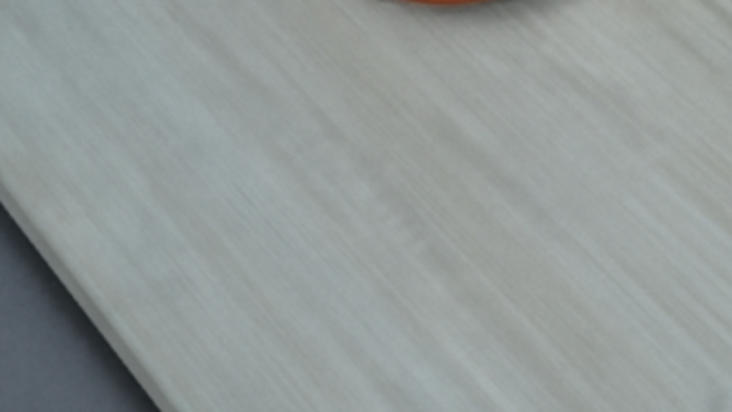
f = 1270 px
Input: Pixel 441,244 — depth?
A) 0.093 m
B) 0.203 m
Output: B
Input: Camera-to-pixel 550,221 range?
A) 0.205 m
B) 0.348 m
C) 0.590 m
D) 1.002 m
Output: A
Input: Tell me how far into the scene pixel 389,274 sits, measured from the camera.
A) 0.201 m
B) 0.142 m
C) 0.100 m
D) 0.284 m
Output: A
Input: Could you estimate how far pixel 593,251 is from the camera?
A) 0.202 m
B) 0.328 m
Output: A
Input: Pixel 430,198: less than 0.3 m from camera?
A) Yes
B) No
Output: A
Input: What distance separates pixel 33,25 from the camera?
A) 0.365 m
B) 0.229 m
Output: B
Input: 0.3 m: is pixel 596,190 farther than that from the camera?
A) Yes
B) No
Output: B
